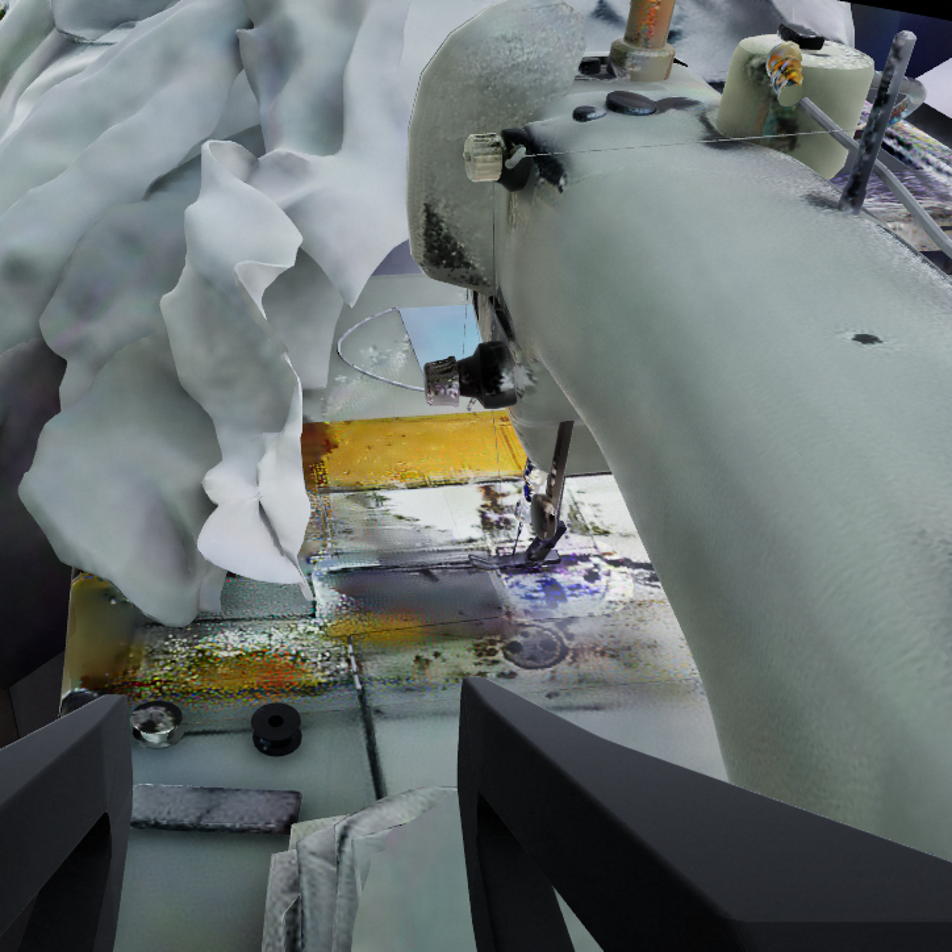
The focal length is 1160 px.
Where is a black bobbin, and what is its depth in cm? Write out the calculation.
Location: (275, 723)
Opposite edges: (274, 703), (278, 755)
Apparent size = sqrt((278 - 274)^2 + (755 - 703)^2) = 52 px
True size ≈ 1.9 cm
Depth = focal length * true size / apparent size = 1160 * 1.9 / 52 = 42.4 cm
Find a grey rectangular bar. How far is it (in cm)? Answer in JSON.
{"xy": [168, 801], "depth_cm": 39.4}
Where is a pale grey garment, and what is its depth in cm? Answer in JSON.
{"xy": [157, 471], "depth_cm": 51.2}
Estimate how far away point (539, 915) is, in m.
0.112
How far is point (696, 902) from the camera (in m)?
0.060
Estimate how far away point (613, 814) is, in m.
0.075
